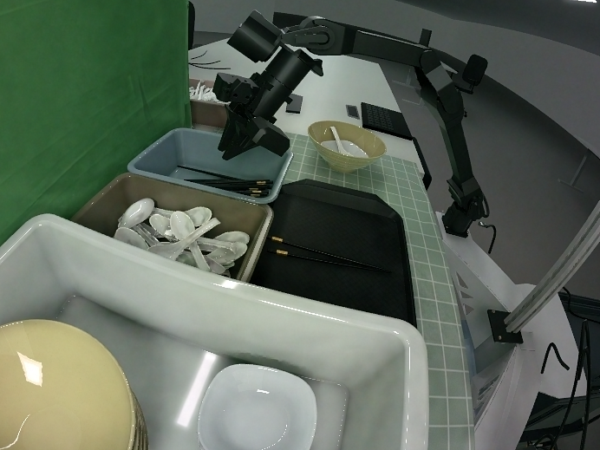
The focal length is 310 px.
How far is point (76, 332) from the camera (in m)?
0.259
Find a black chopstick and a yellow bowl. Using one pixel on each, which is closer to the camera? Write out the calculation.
Black chopstick: at (277, 251), depth: about 54.4 cm
Yellow bowl: at (340, 161), depth: about 74.5 cm
Depths: 54.4 < 74.5
Closer: black chopstick
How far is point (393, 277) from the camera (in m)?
0.528
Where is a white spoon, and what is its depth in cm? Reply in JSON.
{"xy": [175, 251], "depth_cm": 47.0}
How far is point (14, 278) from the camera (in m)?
0.299
